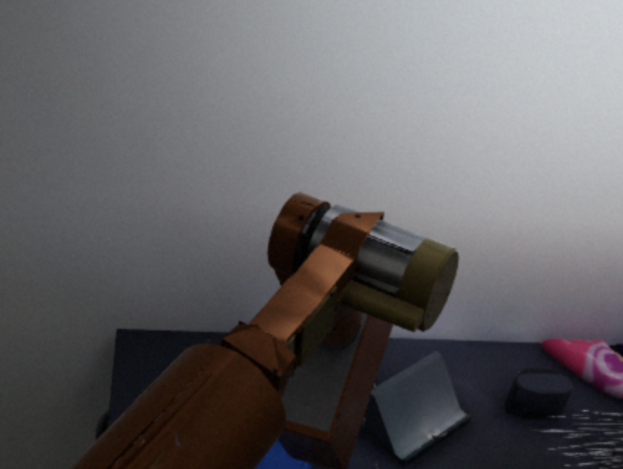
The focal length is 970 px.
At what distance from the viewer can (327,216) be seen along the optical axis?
523 millimetres

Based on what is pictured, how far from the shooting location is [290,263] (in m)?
0.528

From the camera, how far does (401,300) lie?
1.644ft

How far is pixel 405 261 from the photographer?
1.644 feet

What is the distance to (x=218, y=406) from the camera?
406 mm

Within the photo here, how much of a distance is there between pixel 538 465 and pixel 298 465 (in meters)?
0.237

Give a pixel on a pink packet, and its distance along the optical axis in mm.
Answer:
(611, 375), 962 mm

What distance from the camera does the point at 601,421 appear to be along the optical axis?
0.944 meters

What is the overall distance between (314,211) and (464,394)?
47.7 cm

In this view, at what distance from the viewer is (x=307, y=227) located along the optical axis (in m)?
0.523

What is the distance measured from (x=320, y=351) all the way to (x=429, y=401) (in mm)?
279

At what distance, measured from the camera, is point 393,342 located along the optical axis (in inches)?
39.23

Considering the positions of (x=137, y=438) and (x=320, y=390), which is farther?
(x=320, y=390)

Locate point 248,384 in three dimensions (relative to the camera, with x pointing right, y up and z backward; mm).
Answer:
(-27, -65, -417)

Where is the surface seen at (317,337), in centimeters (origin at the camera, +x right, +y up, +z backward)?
(0.3, -5.2, -48.9)

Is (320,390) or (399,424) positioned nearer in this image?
(320,390)

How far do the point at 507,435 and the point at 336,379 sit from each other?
334mm

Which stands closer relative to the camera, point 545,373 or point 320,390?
point 320,390
